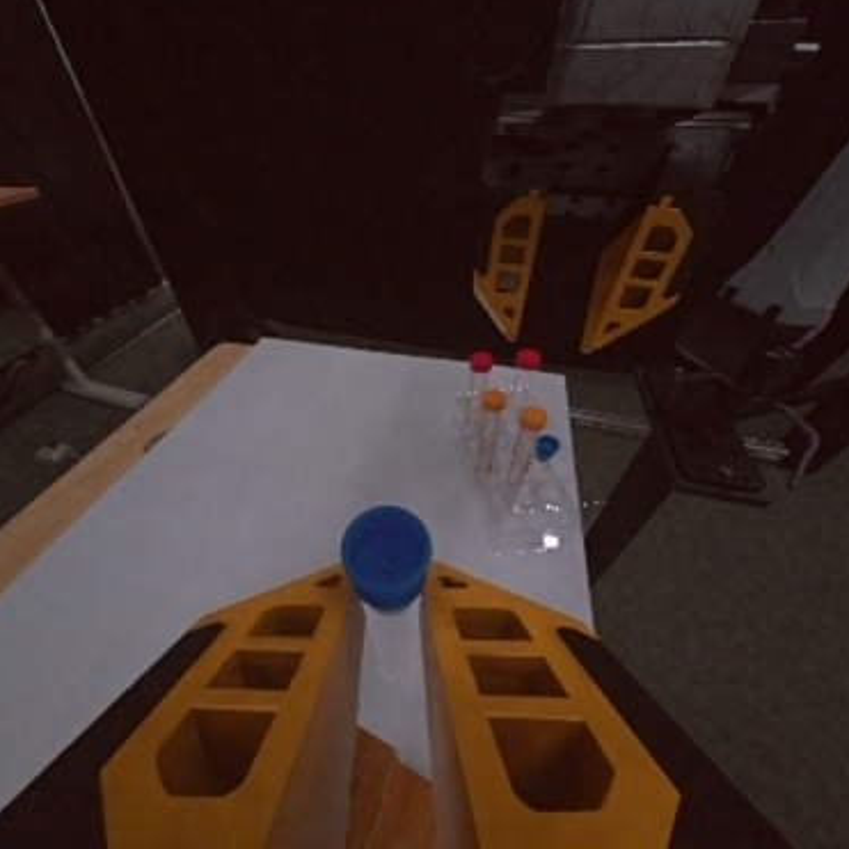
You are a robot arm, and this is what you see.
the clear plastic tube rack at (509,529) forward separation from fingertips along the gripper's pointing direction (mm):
173
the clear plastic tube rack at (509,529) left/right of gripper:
right
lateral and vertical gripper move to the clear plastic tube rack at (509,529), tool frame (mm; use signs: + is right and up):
93, -126
